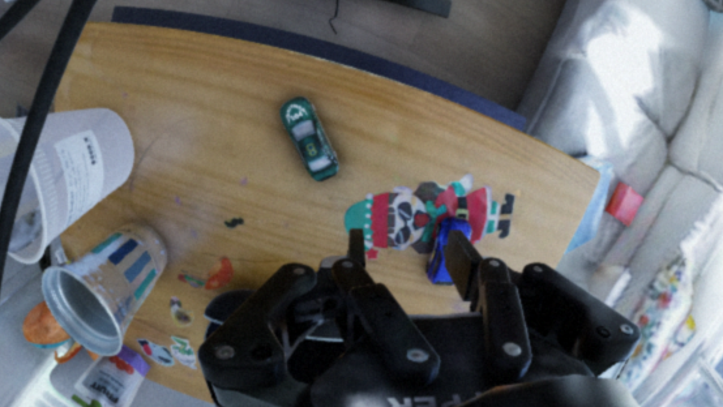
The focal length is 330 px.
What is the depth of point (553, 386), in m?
0.036
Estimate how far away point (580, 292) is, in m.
0.098
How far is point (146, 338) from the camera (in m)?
0.367
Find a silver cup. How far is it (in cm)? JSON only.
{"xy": [101, 292], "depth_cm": 19.4}
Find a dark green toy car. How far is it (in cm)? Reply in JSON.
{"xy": [303, 127], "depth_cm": 25.1}
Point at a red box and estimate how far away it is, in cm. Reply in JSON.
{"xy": [630, 202], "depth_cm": 85.0}
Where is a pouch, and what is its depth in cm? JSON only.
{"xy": [114, 378], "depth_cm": 32.1}
